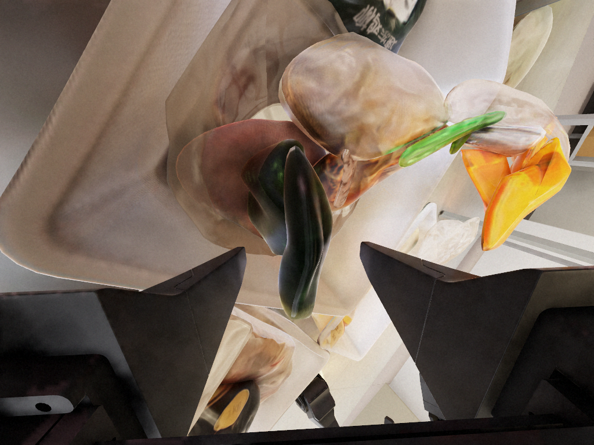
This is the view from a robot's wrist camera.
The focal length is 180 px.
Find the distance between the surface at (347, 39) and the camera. Around 7.9 in
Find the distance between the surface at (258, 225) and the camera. Around 8.1 in
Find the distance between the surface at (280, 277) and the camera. Around 4.1 in
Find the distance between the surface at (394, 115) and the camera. Around 7.1 in
